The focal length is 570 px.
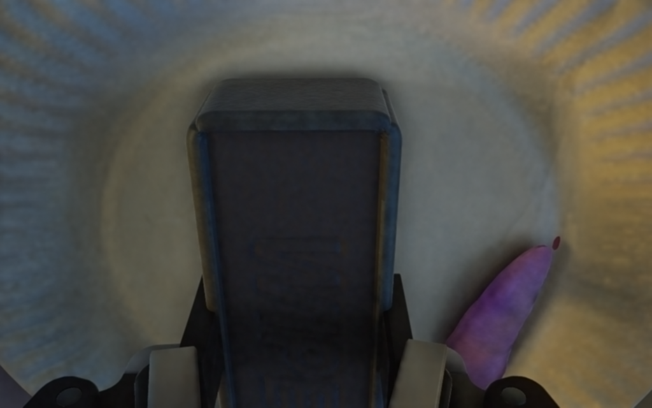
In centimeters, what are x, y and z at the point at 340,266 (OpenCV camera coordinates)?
(0.4, 1.6, 14.7)

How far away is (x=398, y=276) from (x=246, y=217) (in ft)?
0.17

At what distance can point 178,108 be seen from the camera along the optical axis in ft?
0.52

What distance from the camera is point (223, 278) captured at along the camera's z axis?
0.15m

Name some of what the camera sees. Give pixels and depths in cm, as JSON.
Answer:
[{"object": "dark grey eraser block", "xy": [255, 201], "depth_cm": 13.8}]

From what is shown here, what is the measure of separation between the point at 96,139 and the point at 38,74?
25 millimetres

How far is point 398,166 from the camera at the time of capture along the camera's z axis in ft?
0.44

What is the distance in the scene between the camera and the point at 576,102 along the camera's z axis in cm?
15.0

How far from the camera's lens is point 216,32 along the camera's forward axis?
0.15 m

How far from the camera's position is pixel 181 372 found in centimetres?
11.8

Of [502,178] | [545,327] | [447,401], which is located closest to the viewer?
[447,401]

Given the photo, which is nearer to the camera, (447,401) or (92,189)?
(447,401)

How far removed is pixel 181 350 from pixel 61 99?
0.07m

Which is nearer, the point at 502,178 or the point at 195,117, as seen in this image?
the point at 195,117

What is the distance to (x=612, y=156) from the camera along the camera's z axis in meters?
0.15

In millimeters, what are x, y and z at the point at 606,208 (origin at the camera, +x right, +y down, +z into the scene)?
(81, 1, 164)

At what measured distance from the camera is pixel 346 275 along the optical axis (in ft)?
0.49

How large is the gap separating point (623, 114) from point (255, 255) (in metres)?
0.10
